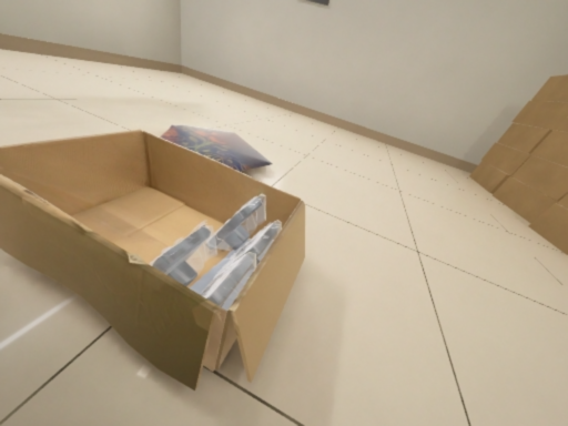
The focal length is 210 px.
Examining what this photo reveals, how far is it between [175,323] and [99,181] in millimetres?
445

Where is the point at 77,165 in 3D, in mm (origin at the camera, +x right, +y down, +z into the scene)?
(-434, -99, 434)

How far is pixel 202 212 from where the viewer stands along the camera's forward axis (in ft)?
1.94

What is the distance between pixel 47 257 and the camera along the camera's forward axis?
1.021 ft

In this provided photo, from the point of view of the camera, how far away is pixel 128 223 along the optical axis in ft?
1.60

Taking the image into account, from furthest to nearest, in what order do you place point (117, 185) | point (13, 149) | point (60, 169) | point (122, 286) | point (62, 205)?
point (117, 185)
point (62, 205)
point (60, 169)
point (13, 149)
point (122, 286)

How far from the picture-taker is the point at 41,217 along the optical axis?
27.2cm

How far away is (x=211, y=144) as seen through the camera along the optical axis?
90.5cm

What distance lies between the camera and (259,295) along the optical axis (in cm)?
27.6

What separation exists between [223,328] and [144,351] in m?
0.13

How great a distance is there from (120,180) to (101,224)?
131 mm

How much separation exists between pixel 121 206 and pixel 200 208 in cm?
18.6

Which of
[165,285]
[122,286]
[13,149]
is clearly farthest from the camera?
[13,149]

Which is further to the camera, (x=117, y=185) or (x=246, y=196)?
(x=117, y=185)

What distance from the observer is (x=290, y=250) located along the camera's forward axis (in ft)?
1.27

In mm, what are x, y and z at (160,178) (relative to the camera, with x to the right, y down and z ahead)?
(-352, -99, 588)

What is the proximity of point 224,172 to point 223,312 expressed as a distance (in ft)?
1.16

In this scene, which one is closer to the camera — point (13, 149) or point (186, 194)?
point (13, 149)

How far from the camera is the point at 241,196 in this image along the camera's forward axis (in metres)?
0.51

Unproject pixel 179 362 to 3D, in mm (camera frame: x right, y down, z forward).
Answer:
(-131, 187, 259)

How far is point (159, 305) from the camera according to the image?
9.58 inches

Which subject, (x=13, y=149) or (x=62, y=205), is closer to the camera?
(x=13, y=149)

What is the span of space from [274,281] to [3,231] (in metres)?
0.43
